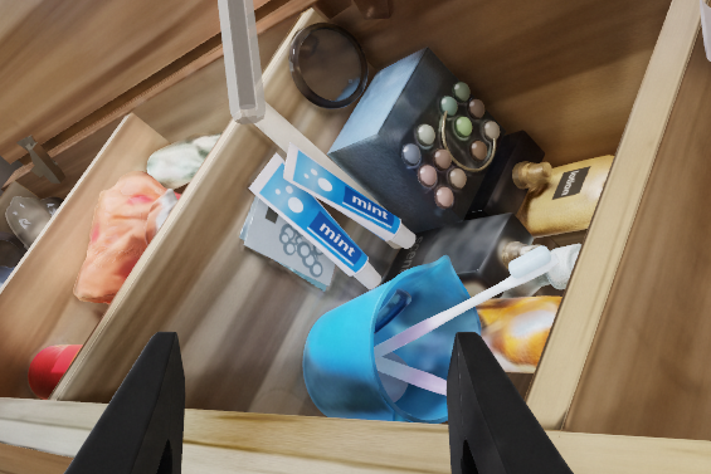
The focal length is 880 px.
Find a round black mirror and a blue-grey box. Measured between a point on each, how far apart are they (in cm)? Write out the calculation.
Round black mirror: at (321, 45), depth ≈ 70.5 cm
Blue-grey box: at (407, 148), depth ≈ 65.8 cm
Offset in the image plane ≈ 10.8 cm
Depth offset = 70.5 - 65.8 = 4.7 cm
Distance = sqrt(offset in the image plane^2 + depth offset^2) = sqrt(10.8^2 + 4.7^2) = 11.8 cm
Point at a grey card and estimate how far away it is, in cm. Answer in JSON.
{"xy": [296, 255], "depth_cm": 66.8}
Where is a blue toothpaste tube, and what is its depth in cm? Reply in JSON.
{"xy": [335, 190], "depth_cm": 67.6}
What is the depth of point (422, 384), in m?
0.623
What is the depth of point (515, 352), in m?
0.605
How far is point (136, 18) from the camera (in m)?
0.866
